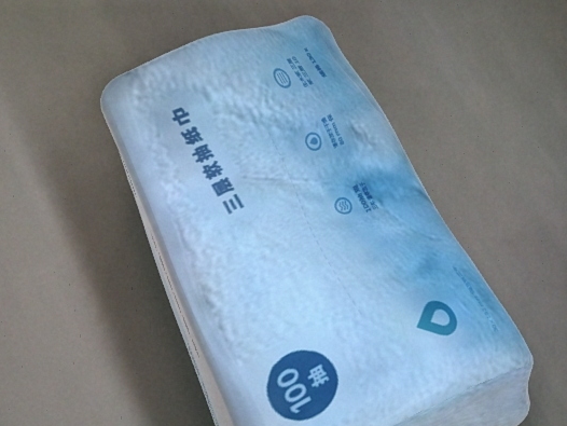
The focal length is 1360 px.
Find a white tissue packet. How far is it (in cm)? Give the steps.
Position in the image: (320, 397)
Edges: (174, 316), (442, 219)
Size in the image = √((442 - 174)² + (316 - 219)²) = 285 px
Actual size ≈ 9.0 cm
Distance from the camera = focal length × actual size / size in the image = 1360 × 9.0 / 285 = 42.9 cm
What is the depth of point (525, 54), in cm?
53.0
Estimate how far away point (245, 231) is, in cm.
42.4
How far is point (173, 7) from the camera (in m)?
0.548
